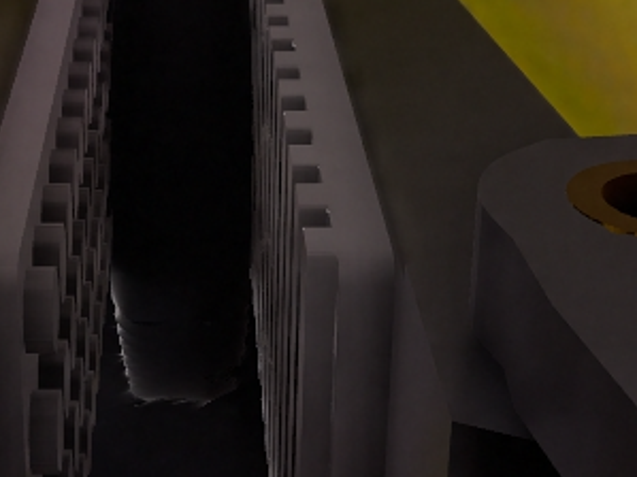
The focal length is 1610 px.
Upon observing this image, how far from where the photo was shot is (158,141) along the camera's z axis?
3.91 inches

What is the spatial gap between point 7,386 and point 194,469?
69 mm

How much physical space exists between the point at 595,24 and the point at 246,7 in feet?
0.143

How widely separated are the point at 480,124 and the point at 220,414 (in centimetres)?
5.8

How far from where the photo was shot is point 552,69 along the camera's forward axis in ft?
0.447

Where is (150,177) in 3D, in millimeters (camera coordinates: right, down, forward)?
(-10, -4, 100)

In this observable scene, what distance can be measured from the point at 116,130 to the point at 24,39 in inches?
1.00

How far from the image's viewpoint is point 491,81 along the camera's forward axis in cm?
7.1

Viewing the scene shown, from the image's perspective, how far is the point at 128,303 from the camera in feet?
0.347

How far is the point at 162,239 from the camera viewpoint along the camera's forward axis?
101 mm

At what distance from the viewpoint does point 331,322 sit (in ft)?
0.188

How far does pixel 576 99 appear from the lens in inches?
5.41

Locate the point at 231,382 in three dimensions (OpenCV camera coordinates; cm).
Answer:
(-0.6, 1.0, 11.3)

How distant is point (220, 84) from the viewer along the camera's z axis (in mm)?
100

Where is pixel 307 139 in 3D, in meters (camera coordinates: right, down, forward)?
(0.000, -0.004, 0.068)

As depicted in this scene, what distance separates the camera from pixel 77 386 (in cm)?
7.2

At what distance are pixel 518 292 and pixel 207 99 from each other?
5.8 centimetres
